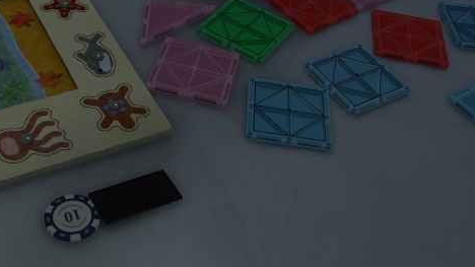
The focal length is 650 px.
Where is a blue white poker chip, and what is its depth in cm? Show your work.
Location: (72, 220)
Endpoints: (44, 217), (100, 217)
Apparent span = 100 − 44 = 56 px
Physical span ≈ 4.0 cm
Depth = focal length × physical span / apparent span = 650 × 4.0 / 56 = 46.4 cm
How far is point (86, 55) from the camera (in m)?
0.589
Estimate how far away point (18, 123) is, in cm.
52.2
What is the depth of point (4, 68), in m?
0.571
